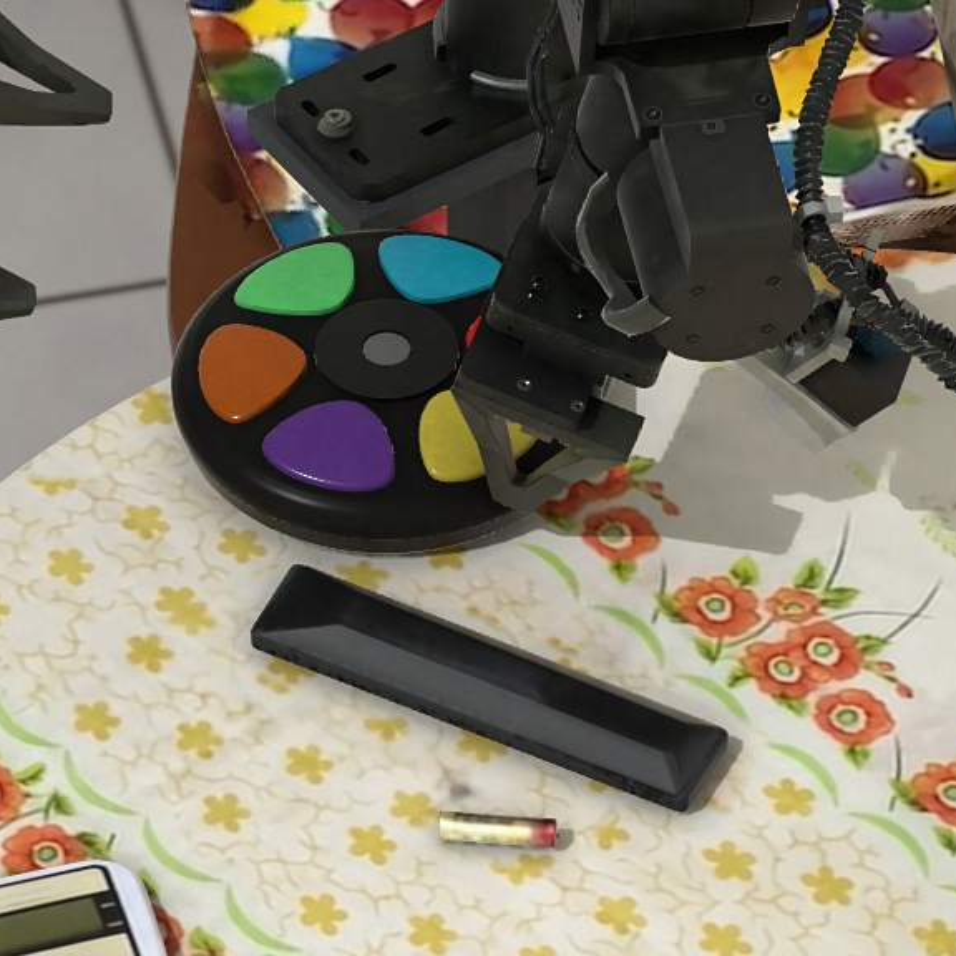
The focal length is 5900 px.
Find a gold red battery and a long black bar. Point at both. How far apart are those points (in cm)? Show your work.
Gold red battery: pixel (468, 827), depth: about 206.6 cm
Long black bar: pixel (686, 754), depth: about 208.2 cm
Difference across the image: about 8.1 cm
Depth difference = 208.2 - 206.6 = 1.6 cm
Straight-line distance = sqrt(difference across the image^2 + depth difference^2) = sqrt(8.1^2 + 1.6^2) = 8.3 cm
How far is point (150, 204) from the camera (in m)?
3.34
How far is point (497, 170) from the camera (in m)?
2.33
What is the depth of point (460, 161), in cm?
231.9
